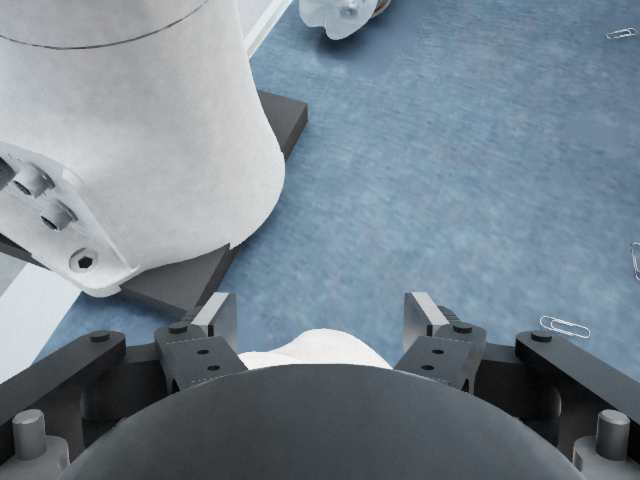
How far from the camera would you say the point at (344, 234) is?
0.340 meters.
How far do you reckon the point at (282, 235) is from the point at (615, 15)?
0.355 meters.
How far is the point at (344, 234) to the point at (488, 141)?
0.131 meters.
Need depth of the point at (615, 15) from the camera.
0.457 meters.
Estimate the camera's range to the point at (282, 235).
0.339 meters.
depth from camera for the point at (488, 141)
0.381 meters.
Hey, which is nearer the camera, the point at (536, 118) or the point at (115, 301)?
The point at (115, 301).
If I'm looking through this camera, how far away is the point at (208, 362)?
0.107 meters.
